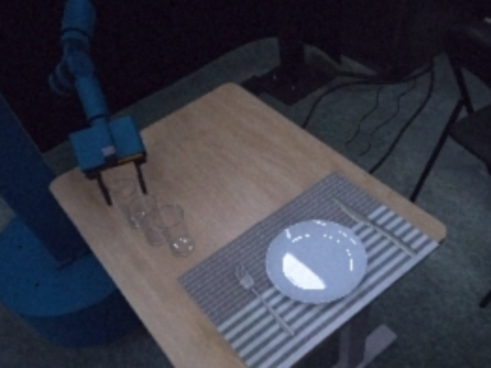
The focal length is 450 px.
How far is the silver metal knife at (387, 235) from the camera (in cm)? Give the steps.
Physical size ≈ 21.6 cm
Opposite edges: (335, 202), (417, 254)
Size in pixels = sqrt((417 - 335)^2 + (254 - 202)^2) = 97 px
Distance from the camera = focal length * physical size / size in pixels = 450 * 21.6 / 97 = 100.2 cm
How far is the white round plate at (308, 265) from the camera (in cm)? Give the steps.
Physical size ≈ 20.2 cm
Opposite edges: (266, 261), (367, 261)
Size in pixels = 367 - 266 = 101 px
Distance from the camera = focal length * physical size / size in pixels = 450 * 20.2 / 101 = 90.0 cm
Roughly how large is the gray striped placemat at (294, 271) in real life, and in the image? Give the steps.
Physical size ≈ 44.7 cm
Opposite edges: (221, 332), (380, 202)
Size in pixels = sqrt((380 - 221)^2 + (332 - 202)^2) = 205 px
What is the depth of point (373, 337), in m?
1.429
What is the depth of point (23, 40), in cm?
158.6
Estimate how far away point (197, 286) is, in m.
0.934
